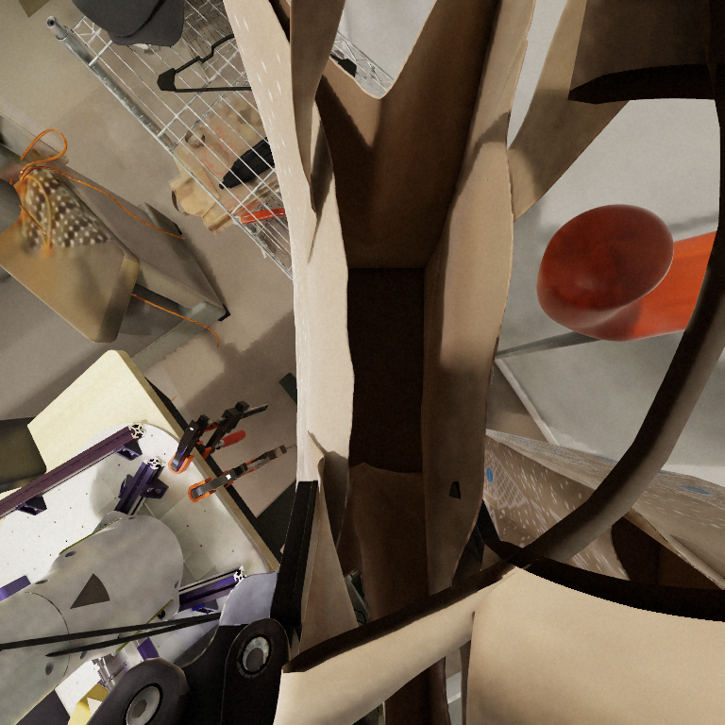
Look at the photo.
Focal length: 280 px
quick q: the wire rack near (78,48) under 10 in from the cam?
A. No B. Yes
A. No

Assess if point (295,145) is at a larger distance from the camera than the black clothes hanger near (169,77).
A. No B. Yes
A. No

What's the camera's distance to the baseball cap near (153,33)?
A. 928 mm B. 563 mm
B. 563 mm

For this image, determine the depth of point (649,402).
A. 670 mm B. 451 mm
A. 670 mm

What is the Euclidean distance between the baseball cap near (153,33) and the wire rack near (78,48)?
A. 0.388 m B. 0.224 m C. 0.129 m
B. 0.224 m

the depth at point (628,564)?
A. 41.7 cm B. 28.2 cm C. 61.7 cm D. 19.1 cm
A. 41.7 cm

